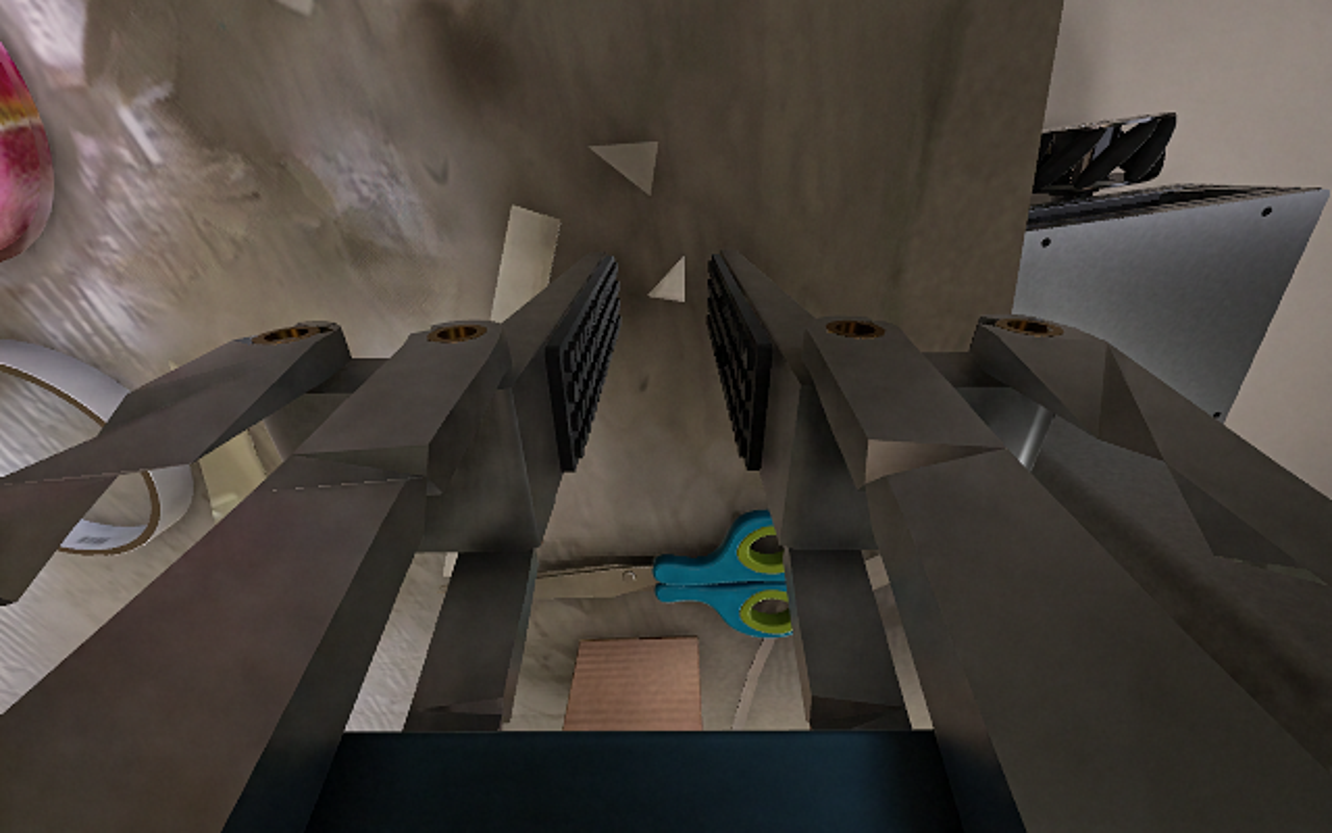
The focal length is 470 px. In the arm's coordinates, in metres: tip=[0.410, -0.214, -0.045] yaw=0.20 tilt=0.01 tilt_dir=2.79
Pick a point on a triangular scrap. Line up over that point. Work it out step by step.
Triangular scrap: at (639, 163)
Spot straight below the gripper: (664, 283)
Error right in the picture ≈ -0.006 m
Error up in the picture ≈ 0.032 m
Picture right, in the arm's axes = (cos(yaw), sin(yaw)) = (cos(0.20), sin(0.20)) = (0.980, 0.199)
Picture up, in the arm's axes = (-sin(yaw), cos(yaw)) = (-0.199, 0.980)
Move = error right × picture right + error up × picture up = -0.006 × (0.980, 0.199) + 0.032 × (-0.199, 0.980) = (-0.012, 0.030) m
Goal = tip + move = (0.410, -0.214) + (-0.012, 0.030) = (0.398, -0.184) m
Length of the move = √((-0.012)² + 0.030²) = 0.032 m
Lined up before moving (within 0.02 m)? 0.032 ≥ 0.02, so no
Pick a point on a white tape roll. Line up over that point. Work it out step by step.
White tape roll: at (55, 377)
Spot straight below the gripper: (664, 283)
Error right in the picture ≈ -0.192 m
Error up in the picture ≈ -0.025 m
Picture right, in the arm's axes = (cos(yaw), sin(yaw)) = (cos(0.20), sin(0.20)) = (0.980, 0.199)
Picture up, in the arm's axes = (-sin(yaw), cos(yaw)) = (-0.199, 0.980)
Move = error right × picture right + error up × picture up = -0.192 × (0.980, 0.199) + (-0.025) × (-0.199, 0.980) = (-0.183, -0.063) m
Goal = tip + move = (0.410, -0.214) + (-0.183, -0.063) = (0.227, -0.277) m
Length of the move = √((-0.183)² + (-0.063)²) = 0.194 m
Lined up before moving (within 0.02 m)? 0.194 ≥ 0.02, so no
